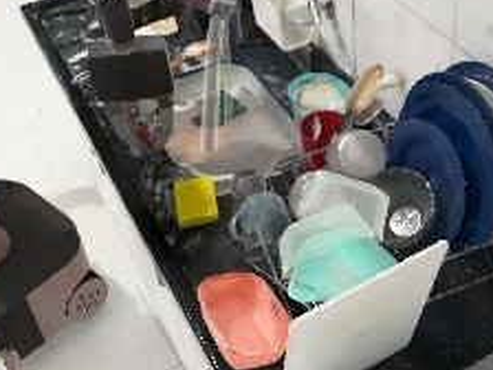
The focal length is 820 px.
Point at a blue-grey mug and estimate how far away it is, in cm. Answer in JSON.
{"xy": [269, 201], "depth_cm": 129.7}
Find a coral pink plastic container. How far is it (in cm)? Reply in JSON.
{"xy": [247, 309], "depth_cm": 133.6}
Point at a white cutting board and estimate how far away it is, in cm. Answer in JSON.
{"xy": [324, 346], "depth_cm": 105.2}
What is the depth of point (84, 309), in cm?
235.8
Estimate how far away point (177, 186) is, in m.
1.556
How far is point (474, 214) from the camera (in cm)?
116.4
